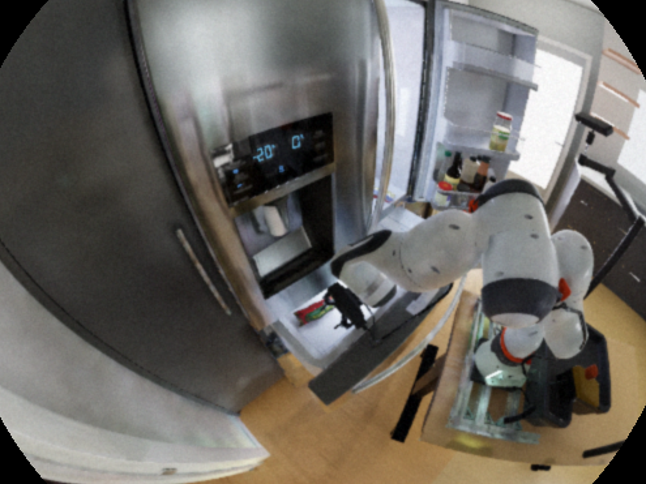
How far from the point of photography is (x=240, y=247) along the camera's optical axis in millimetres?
487

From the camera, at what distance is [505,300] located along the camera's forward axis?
229 millimetres

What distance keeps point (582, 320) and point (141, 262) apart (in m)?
0.890

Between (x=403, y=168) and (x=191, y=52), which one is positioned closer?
(x=191, y=52)

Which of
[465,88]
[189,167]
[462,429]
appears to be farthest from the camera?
[465,88]

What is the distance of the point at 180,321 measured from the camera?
23.15 inches

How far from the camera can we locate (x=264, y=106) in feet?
1.152

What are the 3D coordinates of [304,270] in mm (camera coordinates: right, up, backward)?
(-50, -79, -687)

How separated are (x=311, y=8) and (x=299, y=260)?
2.012 ft

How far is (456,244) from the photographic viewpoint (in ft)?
0.941

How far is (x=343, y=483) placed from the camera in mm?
886

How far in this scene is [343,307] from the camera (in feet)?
2.219

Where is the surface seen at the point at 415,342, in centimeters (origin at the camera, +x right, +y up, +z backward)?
(60.4, -65.2, -146.9)

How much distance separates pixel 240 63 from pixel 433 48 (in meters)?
0.746

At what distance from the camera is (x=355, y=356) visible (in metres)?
0.650

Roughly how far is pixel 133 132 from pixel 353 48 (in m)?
0.426

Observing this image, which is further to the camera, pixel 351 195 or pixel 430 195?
pixel 430 195

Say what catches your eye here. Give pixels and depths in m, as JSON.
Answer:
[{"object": "dark sauce bottle", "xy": [478, 176], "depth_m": 0.856}]
